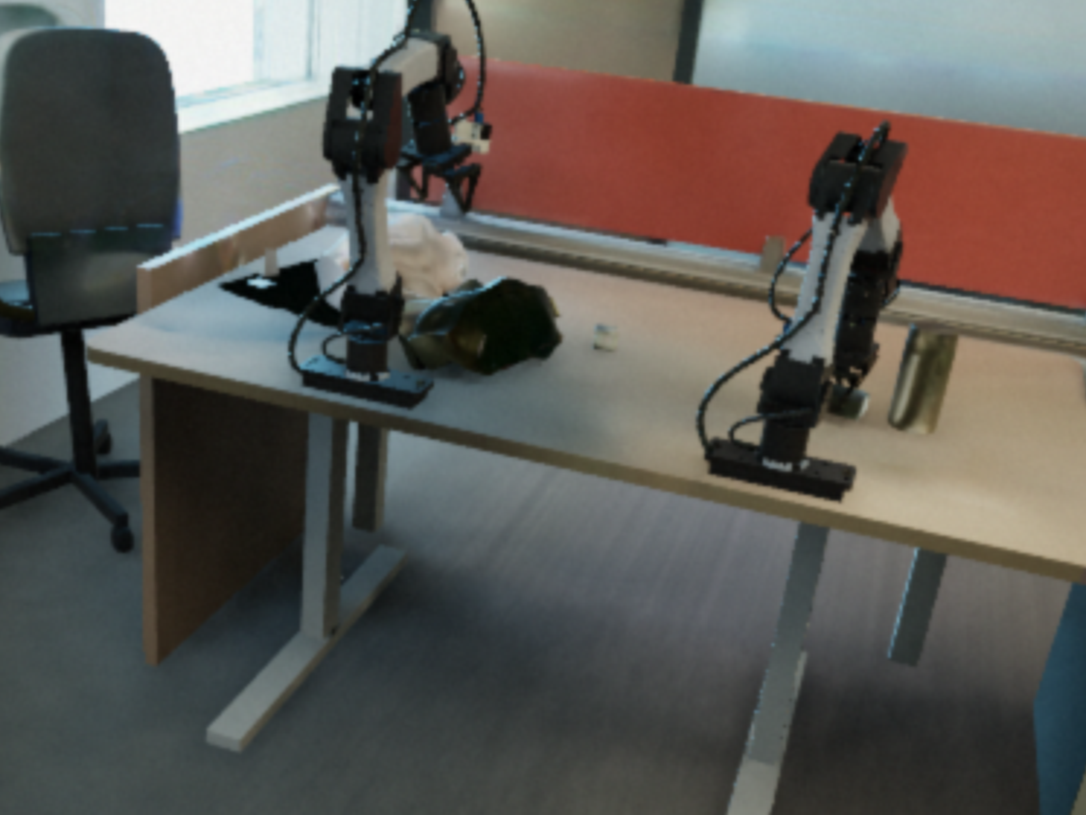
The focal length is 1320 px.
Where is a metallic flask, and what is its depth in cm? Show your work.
Position in the image: (927, 406)
Edge pixels: (909, 433), (936, 323)
Span in pixels = √((936 − 909)² + (433 − 323)²) = 113 px
Actual span ≈ 17.0 cm
Distance from the camera = focal length × actual span ÷ span in pixels = 1320 × 17.0 ÷ 113 = 198.6 cm
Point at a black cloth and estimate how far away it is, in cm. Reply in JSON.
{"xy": [295, 295], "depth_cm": 238.1}
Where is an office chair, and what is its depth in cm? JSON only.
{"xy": [88, 161], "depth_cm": 281.3}
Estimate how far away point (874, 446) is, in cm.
195.0
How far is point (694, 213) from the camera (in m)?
2.63
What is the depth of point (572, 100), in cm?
263.2
